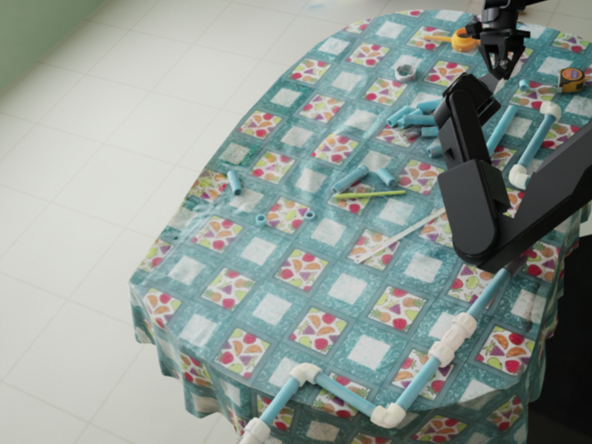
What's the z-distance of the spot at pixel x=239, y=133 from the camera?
1.96 meters.
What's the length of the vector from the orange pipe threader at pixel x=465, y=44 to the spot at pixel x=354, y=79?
0.28 meters.
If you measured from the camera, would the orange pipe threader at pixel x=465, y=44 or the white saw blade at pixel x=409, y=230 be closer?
The white saw blade.
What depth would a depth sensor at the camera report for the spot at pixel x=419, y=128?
1.89 meters.
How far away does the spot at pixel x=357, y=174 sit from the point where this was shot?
1.80 meters.
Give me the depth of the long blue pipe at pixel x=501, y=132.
1.84 meters.
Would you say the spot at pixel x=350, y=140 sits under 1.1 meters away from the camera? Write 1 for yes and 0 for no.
0
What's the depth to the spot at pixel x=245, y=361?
1.54 meters.
